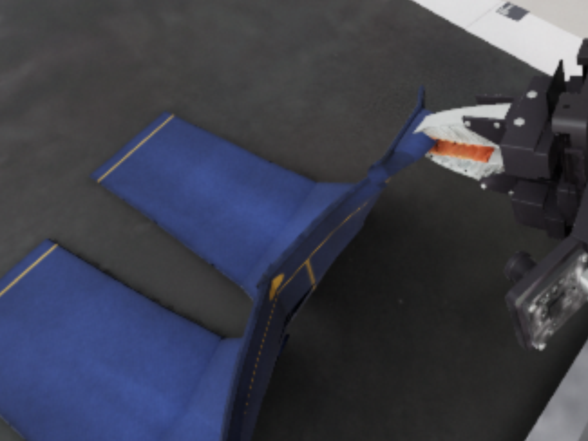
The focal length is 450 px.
Q1. Depth reading at the blue trousers near (96, 414)? Report lengths in millimetres. Leave out the unit.
A1. 459

Q2. I need the depth offset of the spot at (275, 120) relative to the spot at (559, 376), please. Report lengths in millimetres. Leave out the unit.
A2. 198

Q3. What is the depth value of the spot at (333, 243)? Report lengths in millimetres. Leave out the unit.
A3. 303

